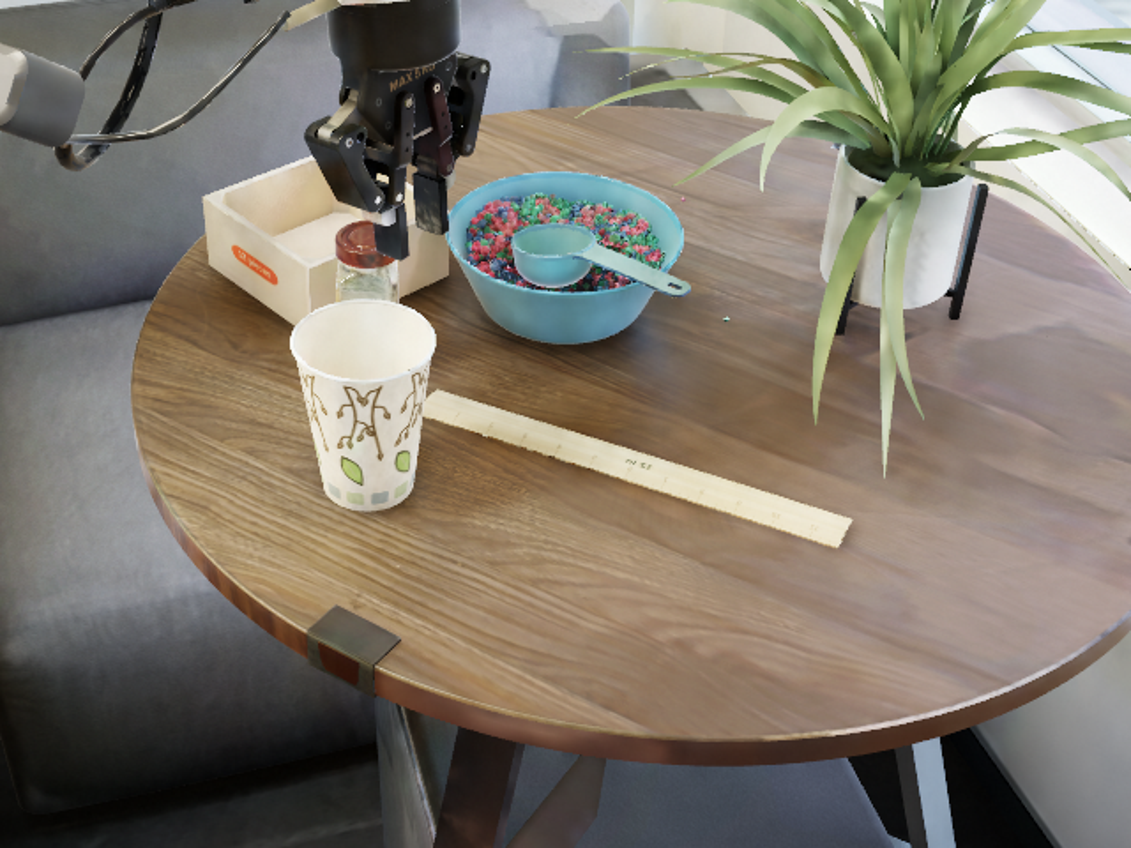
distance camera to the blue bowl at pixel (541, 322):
117 cm
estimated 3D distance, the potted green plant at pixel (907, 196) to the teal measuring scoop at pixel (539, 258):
26 cm
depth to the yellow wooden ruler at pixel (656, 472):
109 cm
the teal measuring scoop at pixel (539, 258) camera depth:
117 cm
